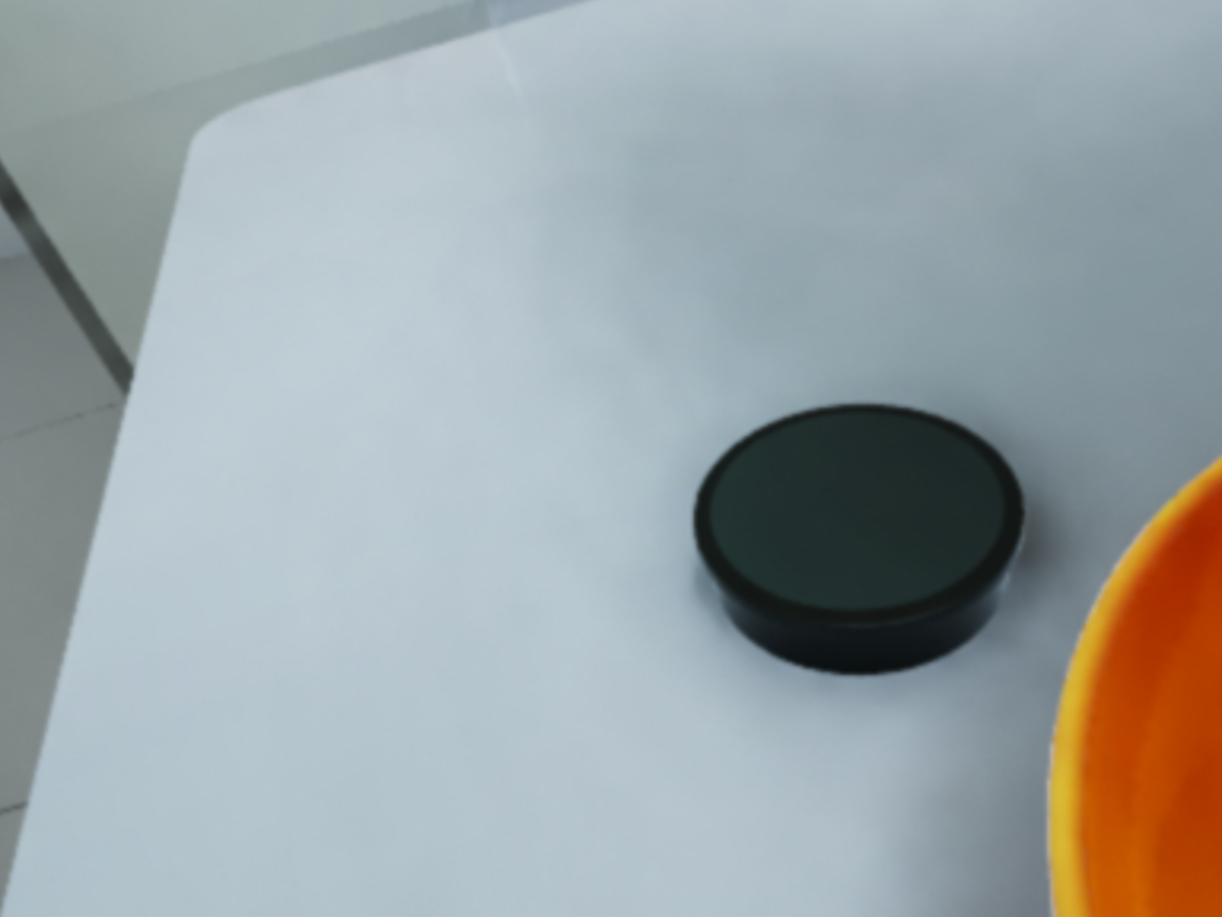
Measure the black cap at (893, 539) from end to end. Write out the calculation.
Actual size: about 4.4 cm
Endpoints: (694, 539), (1020, 539)
Size in pixels = 1020 - 694 = 326 px
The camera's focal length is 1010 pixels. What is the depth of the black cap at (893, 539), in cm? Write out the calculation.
Distance = focal length * actual size / size in pixels = 1010 * 4.4 / 326 = 13.6 cm
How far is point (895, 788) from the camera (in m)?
0.13
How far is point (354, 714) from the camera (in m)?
0.15
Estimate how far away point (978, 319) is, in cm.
19.3
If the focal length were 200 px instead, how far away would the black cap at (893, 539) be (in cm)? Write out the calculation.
Distance = focal length * actual size / size in pixels = 200 * 4.4 / 326 = 2.7 cm
